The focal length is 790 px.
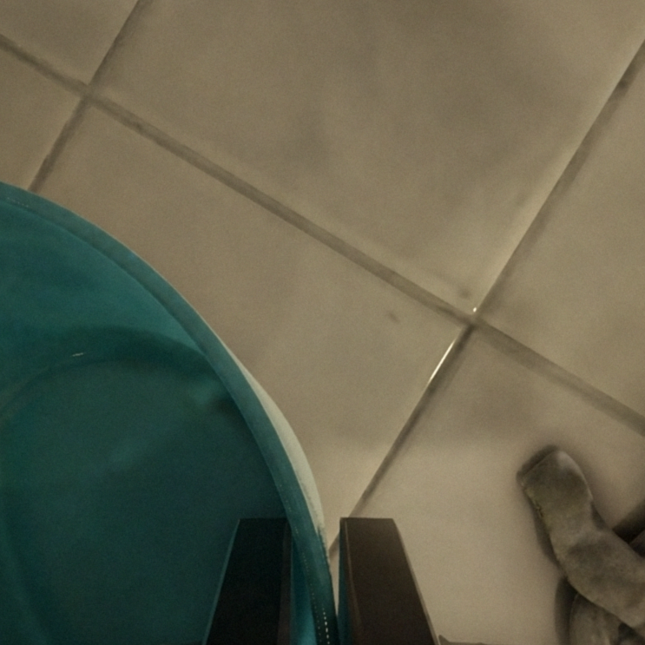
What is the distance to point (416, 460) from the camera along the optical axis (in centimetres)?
17.6

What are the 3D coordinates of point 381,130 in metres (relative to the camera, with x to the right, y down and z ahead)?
(0.014, -0.044, 0.182)

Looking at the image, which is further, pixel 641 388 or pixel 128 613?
pixel 641 388

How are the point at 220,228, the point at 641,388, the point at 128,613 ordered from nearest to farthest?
1. the point at 128,613
2. the point at 641,388
3. the point at 220,228

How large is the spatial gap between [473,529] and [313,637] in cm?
7.8

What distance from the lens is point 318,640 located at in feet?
0.223

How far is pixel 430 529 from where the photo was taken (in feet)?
0.574

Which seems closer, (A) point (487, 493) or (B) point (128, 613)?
(B) point (128, 613)

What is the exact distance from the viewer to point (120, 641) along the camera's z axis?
0.433ft

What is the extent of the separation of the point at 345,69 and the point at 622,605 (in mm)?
127

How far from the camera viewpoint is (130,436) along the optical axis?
0.438 feet

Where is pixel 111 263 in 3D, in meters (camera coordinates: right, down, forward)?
(-0.021, -0.006, 0.077)

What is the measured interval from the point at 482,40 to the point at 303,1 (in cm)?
4.4

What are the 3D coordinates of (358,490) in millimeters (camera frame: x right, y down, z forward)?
(8, 37, 179)

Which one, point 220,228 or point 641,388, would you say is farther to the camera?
point 220,228

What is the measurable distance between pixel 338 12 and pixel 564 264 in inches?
3.11

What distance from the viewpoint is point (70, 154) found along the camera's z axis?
19.8 centimetres

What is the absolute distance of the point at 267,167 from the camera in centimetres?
18.7

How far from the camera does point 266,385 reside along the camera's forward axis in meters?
0.184

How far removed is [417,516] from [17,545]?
83 mm

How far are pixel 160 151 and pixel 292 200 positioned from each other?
0.037 meters

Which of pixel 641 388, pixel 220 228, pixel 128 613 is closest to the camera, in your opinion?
pixel 128 613

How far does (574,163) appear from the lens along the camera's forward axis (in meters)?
0.173
